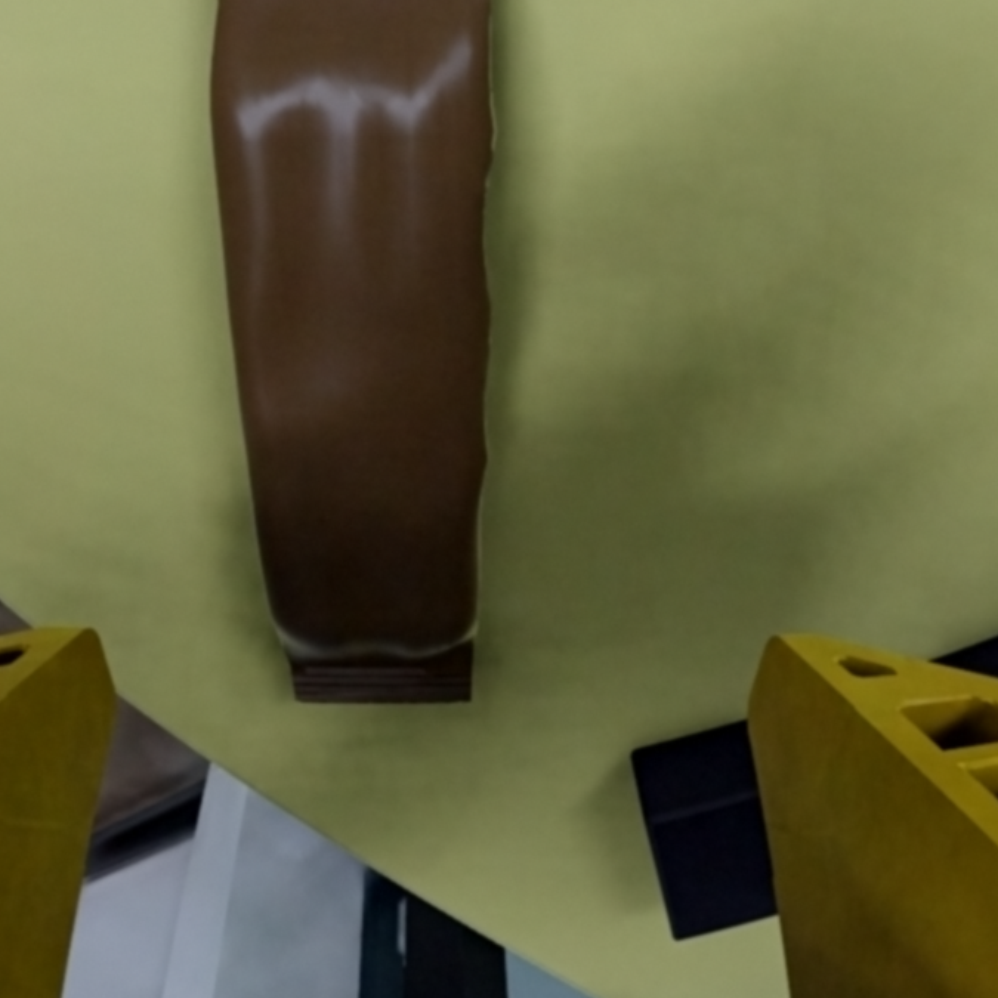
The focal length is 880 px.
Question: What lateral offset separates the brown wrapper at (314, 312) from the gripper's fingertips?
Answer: Left by 1.8 centimeters

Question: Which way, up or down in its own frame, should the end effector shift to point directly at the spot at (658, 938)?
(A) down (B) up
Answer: (A) down

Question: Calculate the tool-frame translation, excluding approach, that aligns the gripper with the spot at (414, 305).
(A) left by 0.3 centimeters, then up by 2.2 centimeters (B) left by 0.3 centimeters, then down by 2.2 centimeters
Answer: (A) left by 0.3 centimeters, then up by 2.2 centimeters

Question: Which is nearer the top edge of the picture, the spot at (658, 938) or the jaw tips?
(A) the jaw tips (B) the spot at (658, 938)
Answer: (A) the jaw tips

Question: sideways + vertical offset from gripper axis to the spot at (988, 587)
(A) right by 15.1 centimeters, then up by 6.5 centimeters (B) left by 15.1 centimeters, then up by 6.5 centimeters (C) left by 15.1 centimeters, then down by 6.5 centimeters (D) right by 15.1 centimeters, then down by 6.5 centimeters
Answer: (D) right by 15.1 centimeters, then down by 6.5 centimeters

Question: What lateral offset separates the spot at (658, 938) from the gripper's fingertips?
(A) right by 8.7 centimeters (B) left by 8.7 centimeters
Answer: (A) right by 8.7 centimeters

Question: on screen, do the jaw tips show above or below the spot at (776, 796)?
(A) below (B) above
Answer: (B) above

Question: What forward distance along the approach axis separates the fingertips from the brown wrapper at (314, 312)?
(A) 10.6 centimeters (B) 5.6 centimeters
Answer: (B) 5.6 centimeters

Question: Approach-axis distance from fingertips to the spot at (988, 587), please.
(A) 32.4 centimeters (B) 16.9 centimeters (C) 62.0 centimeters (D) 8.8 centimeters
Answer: (D) 8.8 centimeters

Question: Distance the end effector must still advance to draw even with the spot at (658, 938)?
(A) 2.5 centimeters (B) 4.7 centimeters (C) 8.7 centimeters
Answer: (C) 8.7 centimeters

